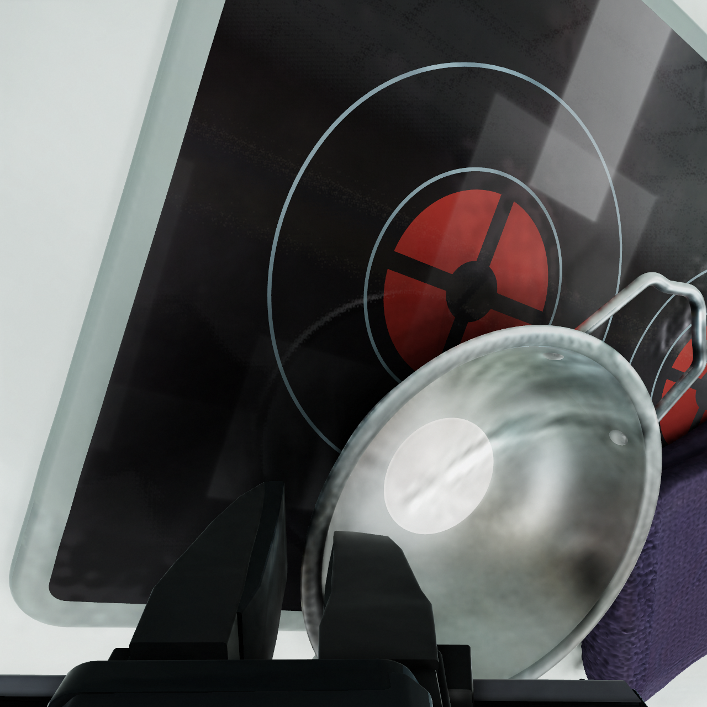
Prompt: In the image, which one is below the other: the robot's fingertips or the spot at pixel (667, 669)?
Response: The spot at pixel (667, 669).

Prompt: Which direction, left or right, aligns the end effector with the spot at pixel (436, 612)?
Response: Right.

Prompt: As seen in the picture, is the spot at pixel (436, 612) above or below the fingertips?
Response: Below.

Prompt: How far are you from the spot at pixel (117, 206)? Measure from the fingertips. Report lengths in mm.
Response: 81 millimeters.

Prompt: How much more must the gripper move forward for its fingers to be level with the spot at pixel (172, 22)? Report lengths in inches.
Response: 0.4 inches.

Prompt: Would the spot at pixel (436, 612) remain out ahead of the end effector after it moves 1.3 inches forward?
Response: No.

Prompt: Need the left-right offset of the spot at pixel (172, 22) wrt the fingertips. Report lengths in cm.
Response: Left by 2.5 centimeters.

